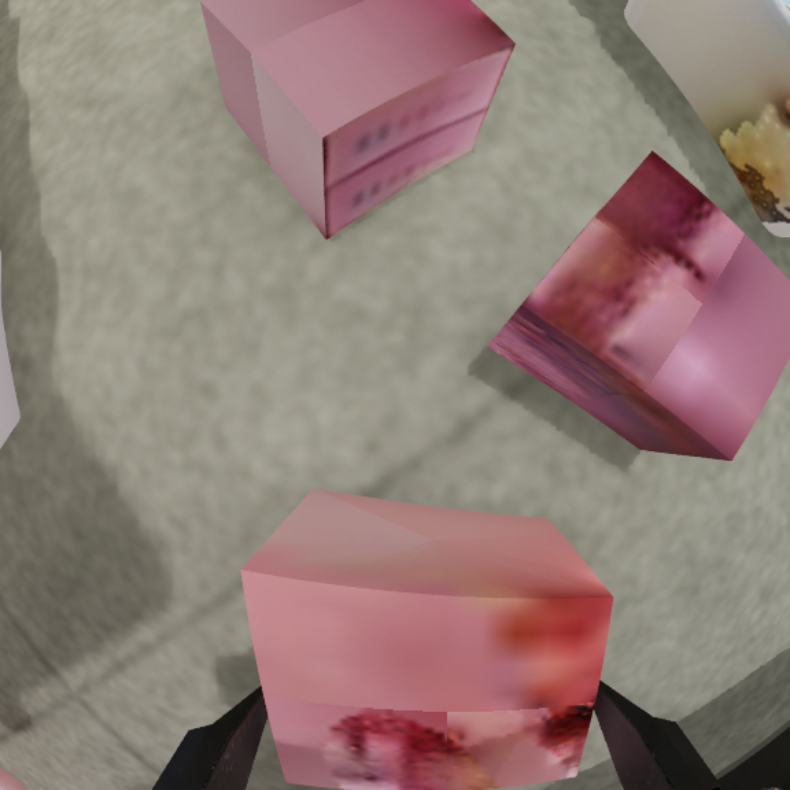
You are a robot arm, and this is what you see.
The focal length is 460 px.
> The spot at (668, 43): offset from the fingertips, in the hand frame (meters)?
right by 0.110, then up by 0.251, then forward by 0.029
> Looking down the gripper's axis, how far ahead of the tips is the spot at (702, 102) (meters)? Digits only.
0.036
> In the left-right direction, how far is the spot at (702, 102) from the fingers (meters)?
right by 0.127
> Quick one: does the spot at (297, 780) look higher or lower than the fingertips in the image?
lower
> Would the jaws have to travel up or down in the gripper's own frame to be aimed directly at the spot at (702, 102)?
up
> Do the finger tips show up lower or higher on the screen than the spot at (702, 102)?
lower
